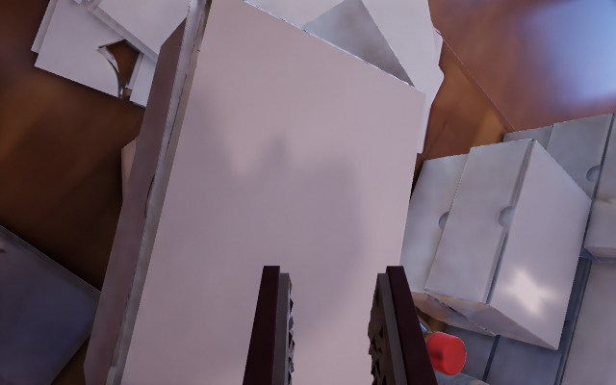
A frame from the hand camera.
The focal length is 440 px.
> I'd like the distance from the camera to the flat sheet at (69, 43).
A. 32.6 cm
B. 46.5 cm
A
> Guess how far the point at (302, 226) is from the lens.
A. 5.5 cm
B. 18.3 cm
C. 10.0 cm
B
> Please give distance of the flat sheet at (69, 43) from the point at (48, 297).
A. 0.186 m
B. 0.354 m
A
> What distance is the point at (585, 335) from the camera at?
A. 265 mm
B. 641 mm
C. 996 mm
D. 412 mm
D
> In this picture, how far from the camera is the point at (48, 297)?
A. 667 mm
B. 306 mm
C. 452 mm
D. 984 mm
B
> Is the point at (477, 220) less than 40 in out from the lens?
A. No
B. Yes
B
